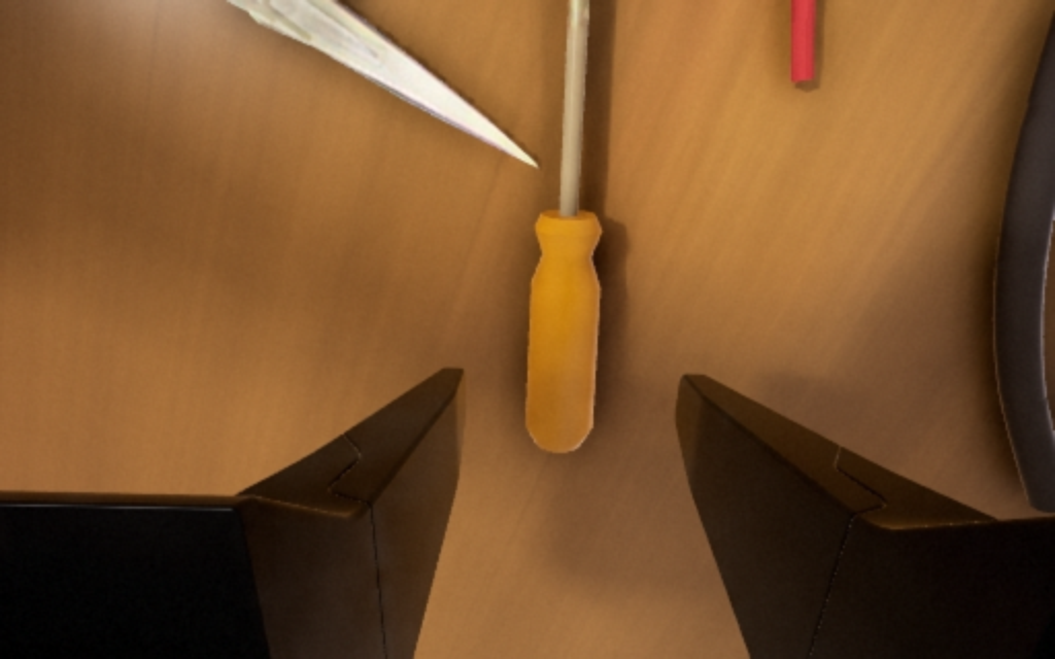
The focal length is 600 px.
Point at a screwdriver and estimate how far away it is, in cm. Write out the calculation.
Location: (555, 410)
Endpoints: (535, 225), (601, 227)
Span in pixels = √((601 - 535)² + (227 - 225)²) = 66 px
Actual span ≈ 1.4 cm
Distance from the camera = focal length × actual span / span in pixels = 600 × 1.4 / 66 = 12.7 cm
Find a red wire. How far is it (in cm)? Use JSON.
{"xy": [798, 27], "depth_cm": 11.7}
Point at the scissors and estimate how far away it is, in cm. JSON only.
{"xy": [394, 62], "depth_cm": 12.0}
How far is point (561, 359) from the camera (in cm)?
13.4
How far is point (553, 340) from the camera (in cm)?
13.2
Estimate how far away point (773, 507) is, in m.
0.077
